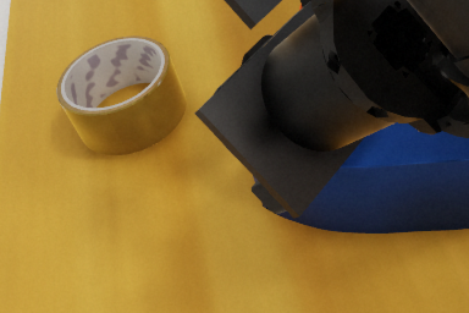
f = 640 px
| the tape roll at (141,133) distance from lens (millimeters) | 479 |
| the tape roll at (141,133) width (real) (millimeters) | 88 |
